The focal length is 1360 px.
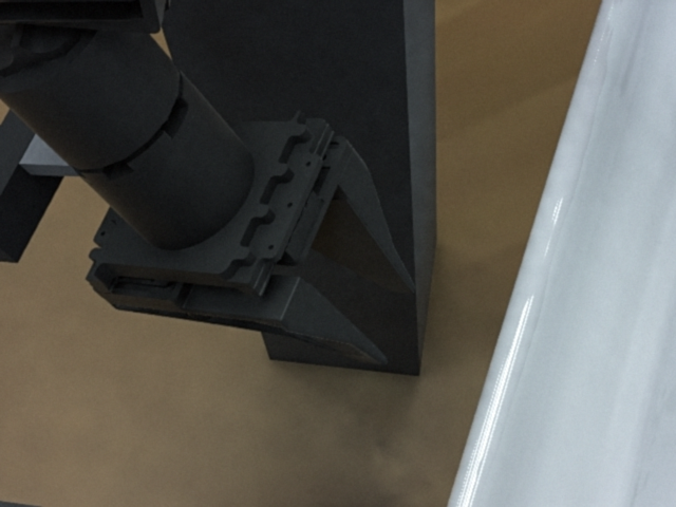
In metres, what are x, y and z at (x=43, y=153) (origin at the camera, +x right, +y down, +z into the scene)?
(-0.124, -0.042, 0.576)

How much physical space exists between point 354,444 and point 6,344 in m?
0.345

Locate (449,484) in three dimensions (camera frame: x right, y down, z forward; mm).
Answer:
(98, 204, 1203)

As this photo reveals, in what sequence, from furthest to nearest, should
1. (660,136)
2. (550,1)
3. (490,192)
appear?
1. (550,1)
2. (490,192)
3. (660,136)

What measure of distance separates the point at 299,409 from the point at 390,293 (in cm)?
21.2

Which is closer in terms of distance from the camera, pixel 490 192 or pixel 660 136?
pixel 660 136

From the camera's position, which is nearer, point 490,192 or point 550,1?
point 490,192

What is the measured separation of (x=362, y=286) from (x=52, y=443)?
359mm

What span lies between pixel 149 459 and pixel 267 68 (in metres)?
0.539

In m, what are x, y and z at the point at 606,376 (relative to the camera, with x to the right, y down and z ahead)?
(0.091, 0.042, 0.460)

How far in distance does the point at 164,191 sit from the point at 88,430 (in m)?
0.767

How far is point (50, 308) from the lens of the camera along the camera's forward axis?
4.273 feet

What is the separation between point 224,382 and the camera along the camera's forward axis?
125.8 cm

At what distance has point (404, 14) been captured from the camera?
28.73 inches

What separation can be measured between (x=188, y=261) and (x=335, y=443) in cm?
70.6

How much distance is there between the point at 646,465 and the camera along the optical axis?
1.514 feet

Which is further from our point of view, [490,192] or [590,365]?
[490,192]

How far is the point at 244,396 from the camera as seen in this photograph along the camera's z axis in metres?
1.251

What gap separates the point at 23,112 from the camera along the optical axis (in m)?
0.489

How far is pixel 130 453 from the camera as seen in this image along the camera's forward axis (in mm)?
1235

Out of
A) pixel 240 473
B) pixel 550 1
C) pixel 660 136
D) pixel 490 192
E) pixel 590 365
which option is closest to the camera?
pixel 590 365

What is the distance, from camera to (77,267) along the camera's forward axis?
131.9 centimetres

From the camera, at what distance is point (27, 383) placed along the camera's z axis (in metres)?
1.271
